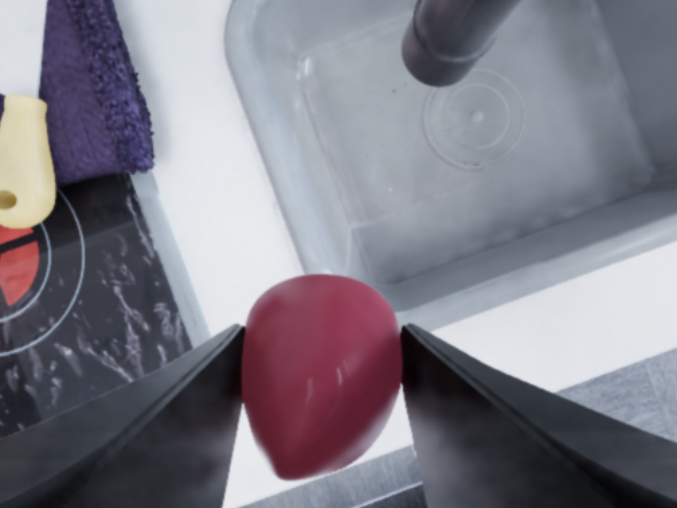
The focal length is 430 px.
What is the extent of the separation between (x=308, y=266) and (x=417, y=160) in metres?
0.11

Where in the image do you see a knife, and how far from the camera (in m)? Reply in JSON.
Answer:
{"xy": [12, 167], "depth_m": 0.163}

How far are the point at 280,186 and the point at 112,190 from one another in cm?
7.6

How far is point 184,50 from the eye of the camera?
7.75 inches

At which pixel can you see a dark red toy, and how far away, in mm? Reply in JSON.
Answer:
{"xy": [297, 385], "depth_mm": 81}

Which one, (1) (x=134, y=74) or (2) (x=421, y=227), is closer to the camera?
(1) (x=134, y=74)

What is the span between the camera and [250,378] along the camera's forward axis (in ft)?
0.29

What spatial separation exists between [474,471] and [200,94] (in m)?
0.19

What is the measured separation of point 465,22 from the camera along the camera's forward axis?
9.7 cm

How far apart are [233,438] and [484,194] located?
0.22m

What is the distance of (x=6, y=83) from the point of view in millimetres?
170

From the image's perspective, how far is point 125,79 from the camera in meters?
0.18

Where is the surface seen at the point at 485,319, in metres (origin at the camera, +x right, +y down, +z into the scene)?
(0.068, 0.030, 0.204)

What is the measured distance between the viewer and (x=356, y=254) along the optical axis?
254 mm

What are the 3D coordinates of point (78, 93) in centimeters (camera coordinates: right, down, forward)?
(-10.8, -6.6, 17.5)

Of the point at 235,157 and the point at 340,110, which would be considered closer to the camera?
the point at 235,157

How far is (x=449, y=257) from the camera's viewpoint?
267mm

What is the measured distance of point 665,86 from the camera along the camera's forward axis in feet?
0.82

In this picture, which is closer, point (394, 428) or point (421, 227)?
point (394, 428)
